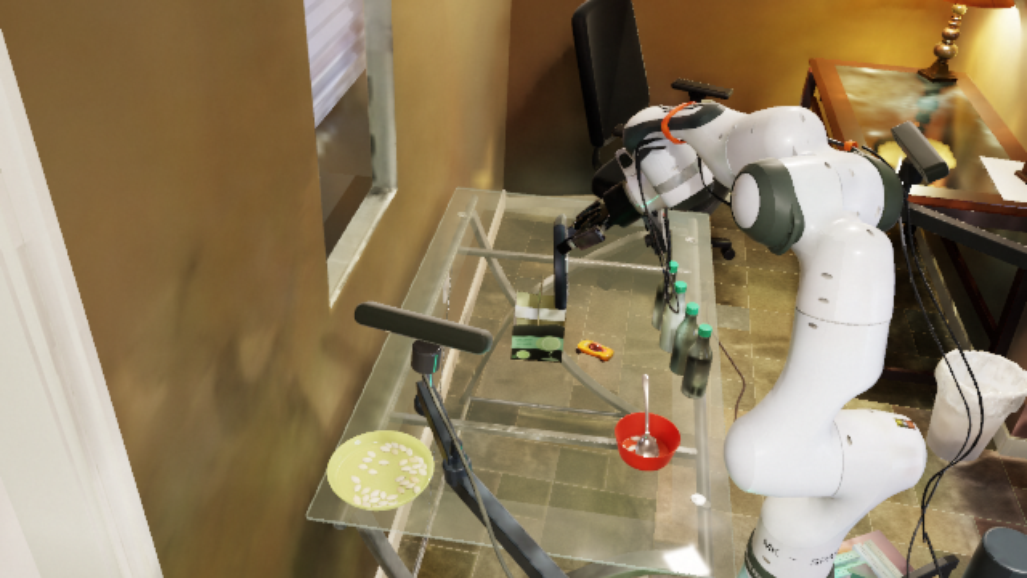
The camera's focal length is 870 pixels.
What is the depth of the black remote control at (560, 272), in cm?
176.7
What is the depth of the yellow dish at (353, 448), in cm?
153.3
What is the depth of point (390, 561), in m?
1.579
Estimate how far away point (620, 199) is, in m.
1.571
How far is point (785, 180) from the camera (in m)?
1.037
